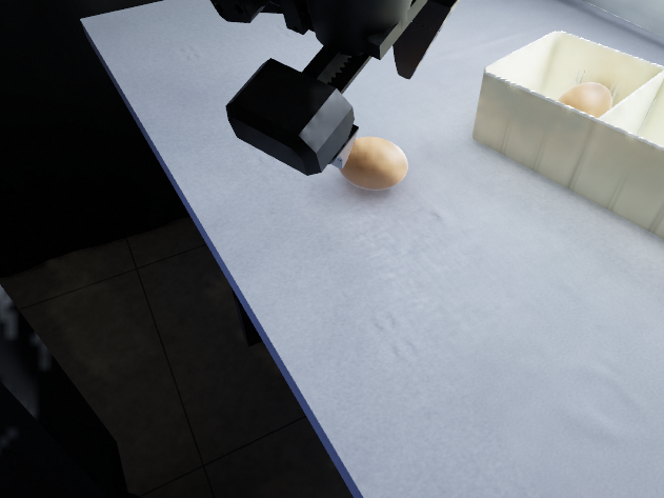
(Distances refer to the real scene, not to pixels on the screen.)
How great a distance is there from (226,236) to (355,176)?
114 mm

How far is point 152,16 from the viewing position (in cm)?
71.6

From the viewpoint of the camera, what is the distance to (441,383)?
0.314 m

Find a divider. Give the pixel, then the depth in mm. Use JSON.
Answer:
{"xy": [629, 116], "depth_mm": 436}

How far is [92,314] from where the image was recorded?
4.273ft

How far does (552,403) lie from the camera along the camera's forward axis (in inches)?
11.96

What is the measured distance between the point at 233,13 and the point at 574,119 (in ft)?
0.880

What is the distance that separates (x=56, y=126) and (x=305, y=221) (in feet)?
3.356

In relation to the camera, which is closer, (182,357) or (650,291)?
(650,291)

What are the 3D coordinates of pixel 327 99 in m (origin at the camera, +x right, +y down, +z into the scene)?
(-0.002, -0.076, 0.265)

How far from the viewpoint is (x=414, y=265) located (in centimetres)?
38.2

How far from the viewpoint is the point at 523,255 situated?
0.388 metres

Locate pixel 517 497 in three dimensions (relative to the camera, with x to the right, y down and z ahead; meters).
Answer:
(0.096, 0.129, 0.268)

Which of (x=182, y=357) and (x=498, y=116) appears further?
(x=182, y=357)

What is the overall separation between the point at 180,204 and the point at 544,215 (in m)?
1.243

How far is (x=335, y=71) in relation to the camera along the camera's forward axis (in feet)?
0.955

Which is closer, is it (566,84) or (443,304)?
(443,304)

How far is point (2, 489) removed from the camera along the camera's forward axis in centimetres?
54.4

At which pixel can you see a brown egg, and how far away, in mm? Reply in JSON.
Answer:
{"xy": [364, 159], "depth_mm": 413}
